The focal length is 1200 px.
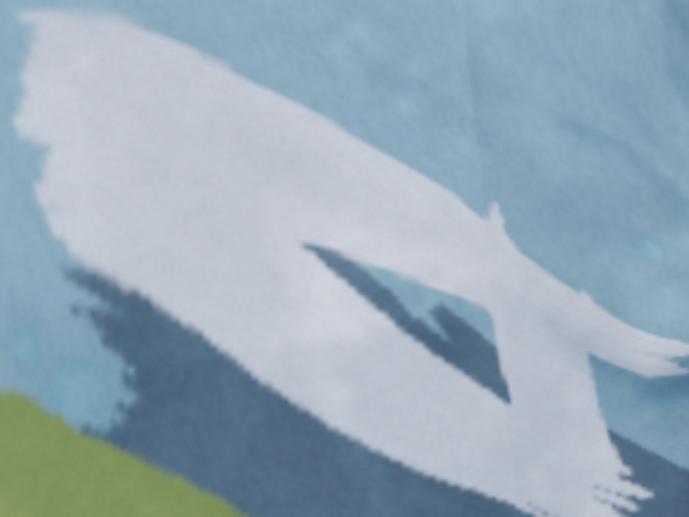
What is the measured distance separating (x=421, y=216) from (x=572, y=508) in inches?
2.03

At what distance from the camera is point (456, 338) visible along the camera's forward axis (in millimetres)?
186

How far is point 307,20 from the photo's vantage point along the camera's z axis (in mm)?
174

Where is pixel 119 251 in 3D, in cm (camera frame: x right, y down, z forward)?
(-3.1, -0.1, 17.6)

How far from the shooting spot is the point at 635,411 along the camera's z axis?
0.18 m

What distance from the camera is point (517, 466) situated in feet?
0.61

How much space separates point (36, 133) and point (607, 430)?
3.69 inches

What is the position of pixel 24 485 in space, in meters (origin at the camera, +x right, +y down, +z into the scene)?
(-0.045, 0.033, 0.183)

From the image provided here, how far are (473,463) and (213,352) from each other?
0.04 metres

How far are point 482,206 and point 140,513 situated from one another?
2.71 inches

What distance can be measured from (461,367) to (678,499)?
1.59 inches

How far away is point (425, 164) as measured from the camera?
0.595ft

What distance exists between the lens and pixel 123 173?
174 millimetres

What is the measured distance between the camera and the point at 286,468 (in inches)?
7.32

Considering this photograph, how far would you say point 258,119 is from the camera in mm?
176

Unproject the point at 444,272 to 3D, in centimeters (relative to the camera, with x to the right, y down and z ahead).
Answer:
(1.6, 0.2, 18.6)

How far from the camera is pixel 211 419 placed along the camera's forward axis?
0.18m
